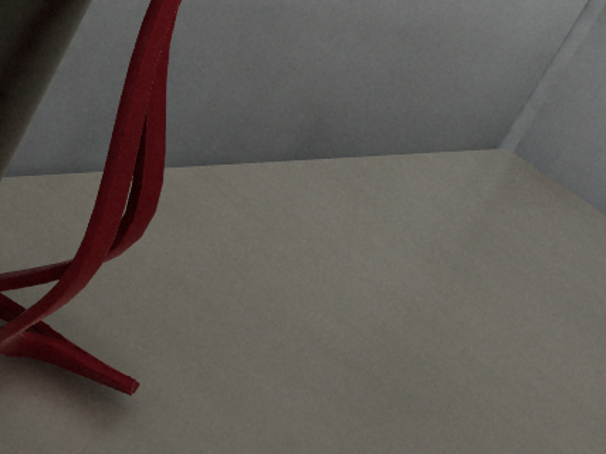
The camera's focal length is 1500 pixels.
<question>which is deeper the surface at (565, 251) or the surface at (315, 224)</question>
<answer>surface at (565, 251)</answer>
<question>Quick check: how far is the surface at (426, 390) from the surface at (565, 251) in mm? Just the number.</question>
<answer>251</answer>
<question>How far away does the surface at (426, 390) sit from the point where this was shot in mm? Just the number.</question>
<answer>457</answer>
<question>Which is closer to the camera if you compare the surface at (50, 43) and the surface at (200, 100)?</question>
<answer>surface at (50, 43)</answer>
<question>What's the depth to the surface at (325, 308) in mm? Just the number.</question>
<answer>475</answer>
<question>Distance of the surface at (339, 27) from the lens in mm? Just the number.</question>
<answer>576</answer>
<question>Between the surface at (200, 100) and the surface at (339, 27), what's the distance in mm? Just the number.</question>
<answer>80</answer>
